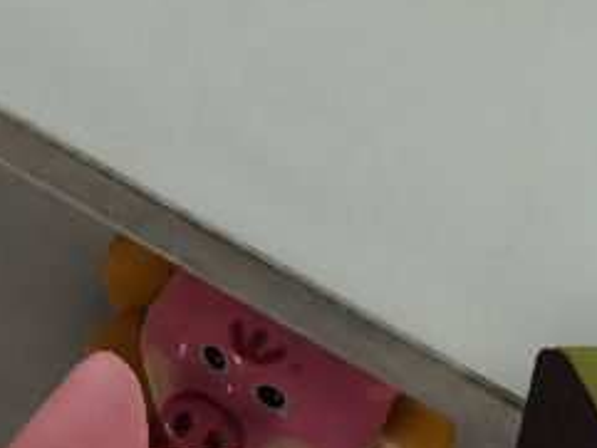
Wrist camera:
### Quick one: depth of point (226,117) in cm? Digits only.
13.5

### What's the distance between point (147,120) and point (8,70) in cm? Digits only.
1.1

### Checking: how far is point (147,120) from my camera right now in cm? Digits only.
13.5

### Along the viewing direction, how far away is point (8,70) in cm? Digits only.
13.4

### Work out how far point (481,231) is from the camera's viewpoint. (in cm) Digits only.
13.5

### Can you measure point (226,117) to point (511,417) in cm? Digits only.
2.9

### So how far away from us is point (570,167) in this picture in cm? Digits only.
13.7

